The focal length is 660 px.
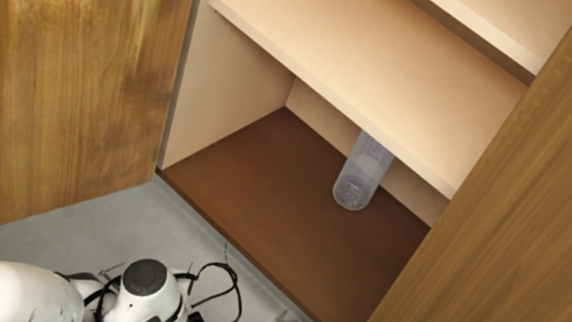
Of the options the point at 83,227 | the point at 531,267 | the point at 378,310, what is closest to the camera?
the point at 531,267

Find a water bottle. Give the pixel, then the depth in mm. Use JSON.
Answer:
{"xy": [357, 178], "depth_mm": 1143}

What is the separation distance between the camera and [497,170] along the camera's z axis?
68.1 cm

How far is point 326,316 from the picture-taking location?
103.6 cm

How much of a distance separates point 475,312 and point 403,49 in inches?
15.57

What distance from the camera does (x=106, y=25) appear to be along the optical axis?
0.847 metres

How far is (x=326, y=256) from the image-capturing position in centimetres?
111.8

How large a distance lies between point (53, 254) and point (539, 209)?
4.003 feet

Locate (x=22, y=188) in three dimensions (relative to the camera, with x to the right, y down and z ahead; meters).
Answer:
(-0.375, 0.039, 0.983)

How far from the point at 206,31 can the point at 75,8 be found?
21.3 centimetres

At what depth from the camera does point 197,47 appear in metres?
0.981

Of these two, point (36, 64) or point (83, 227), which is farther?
point (83, 227)

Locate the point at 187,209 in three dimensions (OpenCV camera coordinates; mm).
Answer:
(-255, 127, 1753)

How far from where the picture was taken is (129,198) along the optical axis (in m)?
1.744

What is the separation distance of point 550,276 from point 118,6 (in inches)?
23.77

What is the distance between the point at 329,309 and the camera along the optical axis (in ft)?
3.432

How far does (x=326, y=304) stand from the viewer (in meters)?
1.051

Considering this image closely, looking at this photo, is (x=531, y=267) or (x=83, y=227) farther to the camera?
(x=83, y=227)
